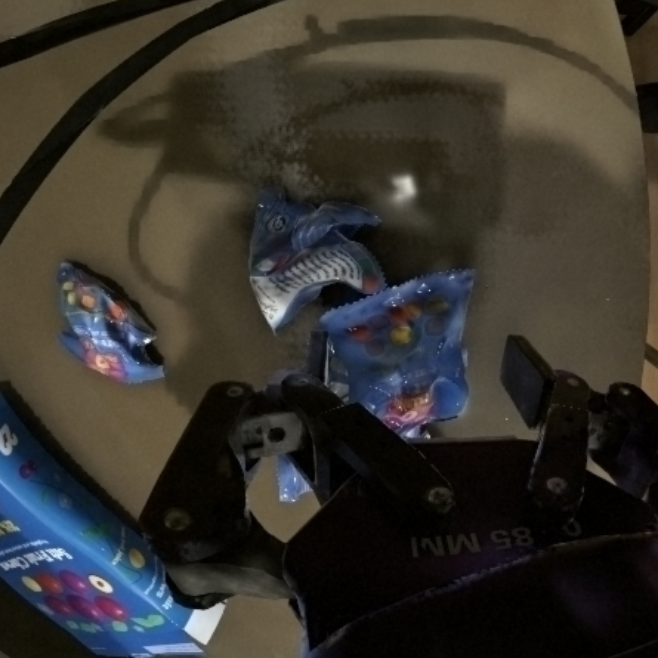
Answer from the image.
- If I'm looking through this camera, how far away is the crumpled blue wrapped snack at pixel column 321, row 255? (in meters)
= 0.167
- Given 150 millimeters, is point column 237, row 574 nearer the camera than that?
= yes
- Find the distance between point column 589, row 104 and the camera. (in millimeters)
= 150
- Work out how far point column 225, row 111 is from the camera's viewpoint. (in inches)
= 6.4
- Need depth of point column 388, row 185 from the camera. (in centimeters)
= 17.4
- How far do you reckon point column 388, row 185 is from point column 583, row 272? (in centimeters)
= 11.1
